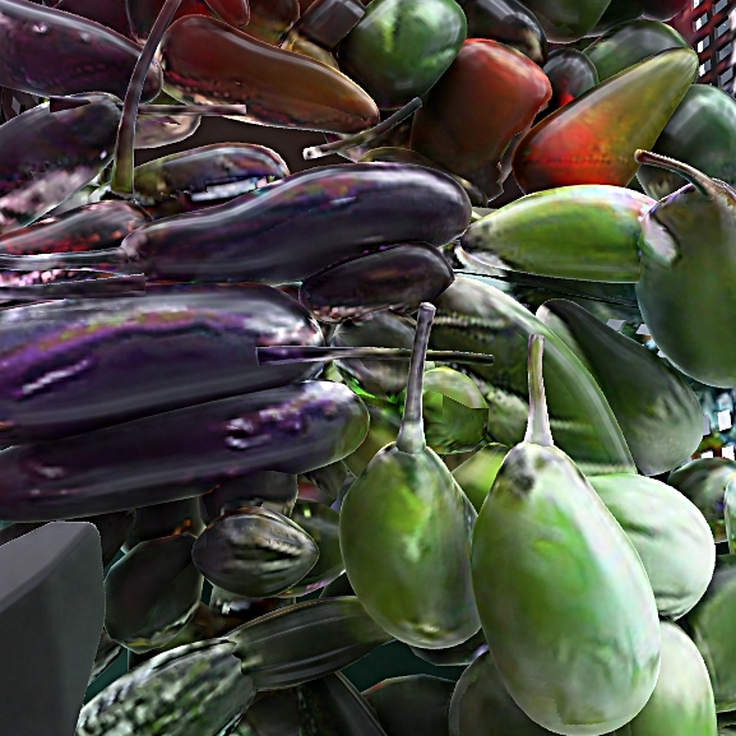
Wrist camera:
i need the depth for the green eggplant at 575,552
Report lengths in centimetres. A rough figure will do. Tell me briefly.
Looks like 35 centimeters.

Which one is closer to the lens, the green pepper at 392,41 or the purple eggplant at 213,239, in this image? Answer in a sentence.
The closer one is the purple eggplant.

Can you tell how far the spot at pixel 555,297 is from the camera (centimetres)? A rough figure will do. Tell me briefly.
47 centimeters.

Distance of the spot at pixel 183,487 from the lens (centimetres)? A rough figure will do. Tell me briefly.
About 38 centimeters from the camera.

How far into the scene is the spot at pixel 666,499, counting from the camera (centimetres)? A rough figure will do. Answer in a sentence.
It's about 40 centimeters away.

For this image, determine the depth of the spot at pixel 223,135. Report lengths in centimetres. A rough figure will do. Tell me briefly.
54 centimeters from the camera.

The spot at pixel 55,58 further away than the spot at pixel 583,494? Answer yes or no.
Yes.

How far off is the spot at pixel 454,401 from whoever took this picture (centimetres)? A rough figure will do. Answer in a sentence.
I'd say 40 centimeters.

